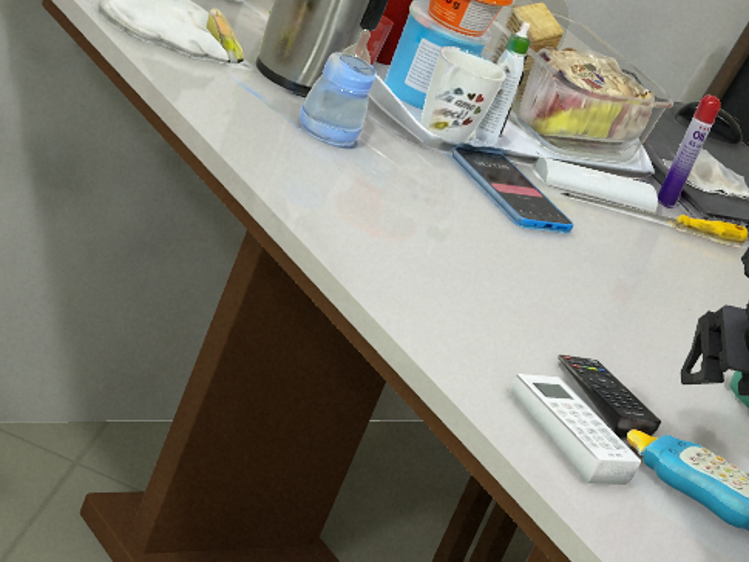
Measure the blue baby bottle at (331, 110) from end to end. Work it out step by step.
Actual size ≈ 7.0 cm
Edges: (306, 100), (362, 123)
Size in the image = sqrt((362 - 306)^2 + (123 - 100)^2) = 61 px
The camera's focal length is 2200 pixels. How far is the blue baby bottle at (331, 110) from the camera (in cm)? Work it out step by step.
Depth = focal length * actual size / size in the image = 2200 * 7.0 / 61 = 252.5 cm
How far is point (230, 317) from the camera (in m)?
2.870
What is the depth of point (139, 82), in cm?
248.0
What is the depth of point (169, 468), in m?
2.965
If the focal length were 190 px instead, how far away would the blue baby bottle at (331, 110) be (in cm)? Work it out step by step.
Depth = focal length * actual size / size in the image = 190 * 7.0 / 61 = 21.8 cm
